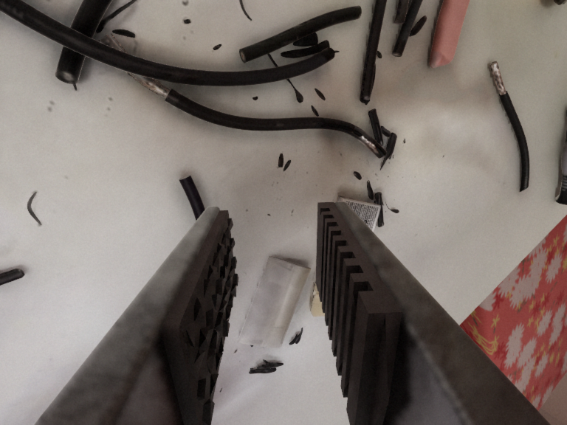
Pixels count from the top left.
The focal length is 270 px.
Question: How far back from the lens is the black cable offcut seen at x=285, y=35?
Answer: 10.9 centimeters

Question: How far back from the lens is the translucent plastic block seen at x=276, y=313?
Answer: 14.0 centimeters

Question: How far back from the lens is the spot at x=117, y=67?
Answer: 8.4 centimeters

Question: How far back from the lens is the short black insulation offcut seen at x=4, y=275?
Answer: 8.8 centimeters

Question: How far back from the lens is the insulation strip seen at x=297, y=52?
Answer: 11.6 centimeters

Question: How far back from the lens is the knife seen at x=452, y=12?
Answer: 14.2 centimeters

